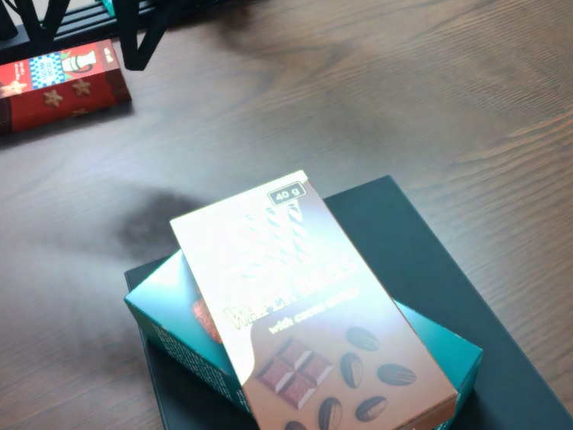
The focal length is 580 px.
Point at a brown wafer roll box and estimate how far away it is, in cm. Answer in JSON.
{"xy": [253, 273], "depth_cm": 27.0}
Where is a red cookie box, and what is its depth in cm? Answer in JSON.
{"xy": [0, 99], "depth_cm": 53.8}
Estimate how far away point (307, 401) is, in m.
0.229
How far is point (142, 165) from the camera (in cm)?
53.3
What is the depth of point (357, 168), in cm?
52.5
